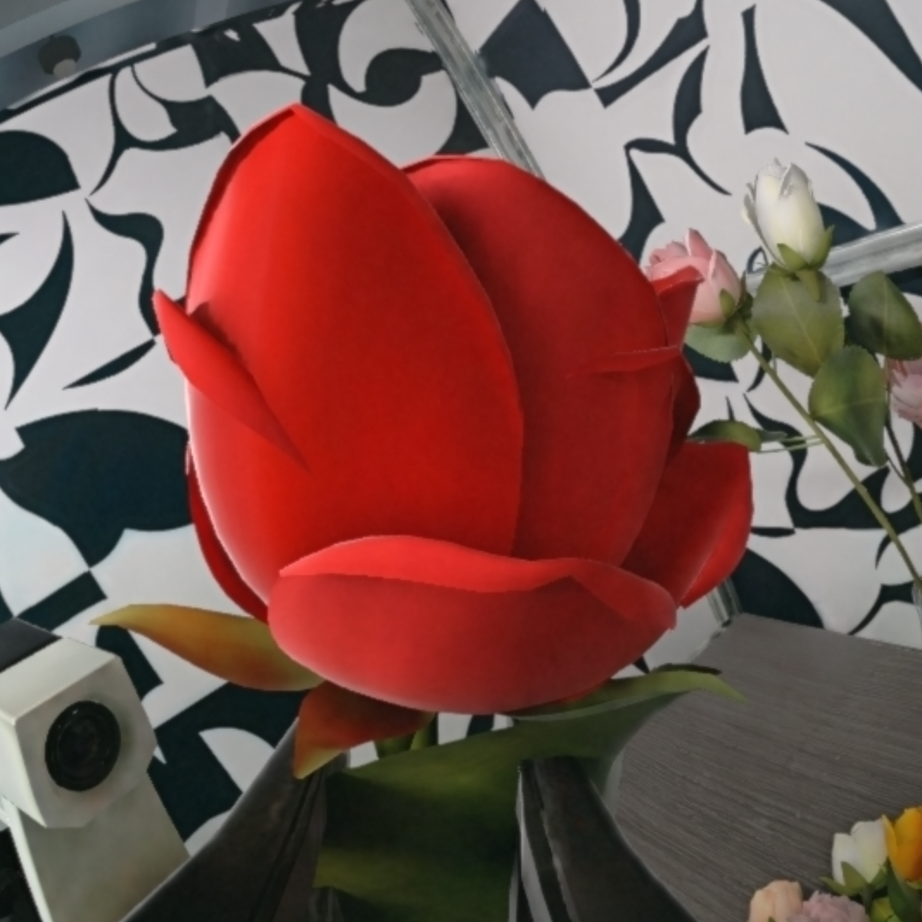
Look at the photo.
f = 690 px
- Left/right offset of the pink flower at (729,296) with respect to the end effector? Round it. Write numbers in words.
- fifteen centimetres to the right
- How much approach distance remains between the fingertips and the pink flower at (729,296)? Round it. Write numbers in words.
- twenty-nine centimetres
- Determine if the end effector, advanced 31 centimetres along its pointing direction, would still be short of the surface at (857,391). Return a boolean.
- false
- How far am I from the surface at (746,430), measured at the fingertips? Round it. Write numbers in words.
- thirty-five centimetres
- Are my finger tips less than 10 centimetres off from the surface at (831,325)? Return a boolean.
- false
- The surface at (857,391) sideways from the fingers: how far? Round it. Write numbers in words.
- eighteen centimetres to the right
